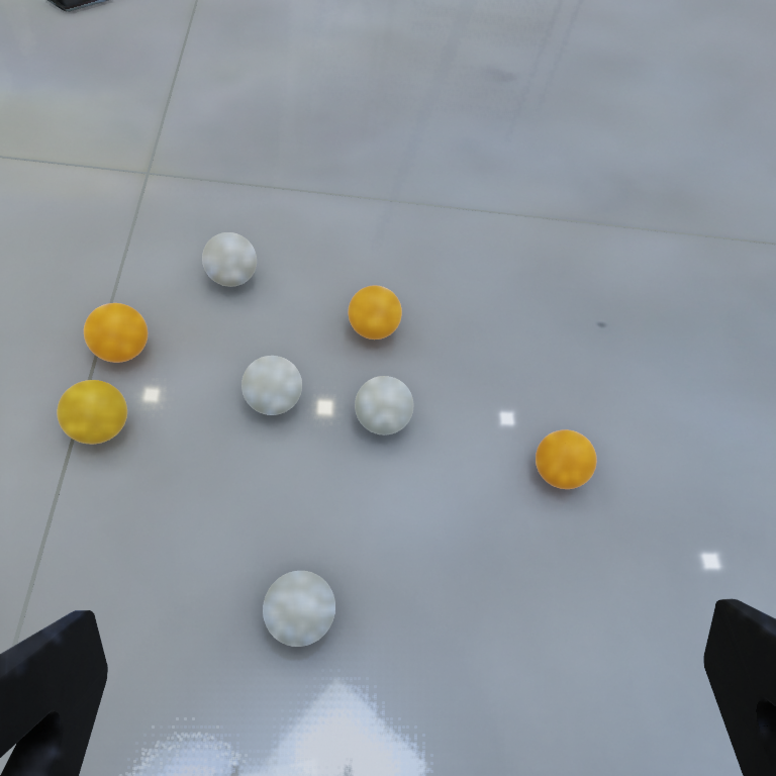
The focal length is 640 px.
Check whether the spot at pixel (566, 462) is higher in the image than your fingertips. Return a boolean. true
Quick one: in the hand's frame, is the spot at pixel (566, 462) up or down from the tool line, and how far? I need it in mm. 133 mm down
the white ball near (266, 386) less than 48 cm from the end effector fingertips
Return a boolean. true
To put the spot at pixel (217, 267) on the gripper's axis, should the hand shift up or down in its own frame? down
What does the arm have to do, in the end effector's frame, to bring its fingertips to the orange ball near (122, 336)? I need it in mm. 176 mm left, then 58 mm down, then 323 mm forward
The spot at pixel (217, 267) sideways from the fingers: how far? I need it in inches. 5.0 in left
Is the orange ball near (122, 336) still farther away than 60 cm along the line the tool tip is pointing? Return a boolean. false
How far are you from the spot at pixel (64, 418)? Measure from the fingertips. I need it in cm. 34.7 cm
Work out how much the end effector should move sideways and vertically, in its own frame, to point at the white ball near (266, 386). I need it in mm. 80 mm left, then 85 mm down
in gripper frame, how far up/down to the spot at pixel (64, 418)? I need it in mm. 92 mm down
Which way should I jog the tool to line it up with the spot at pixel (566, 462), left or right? right
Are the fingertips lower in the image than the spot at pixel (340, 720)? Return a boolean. false
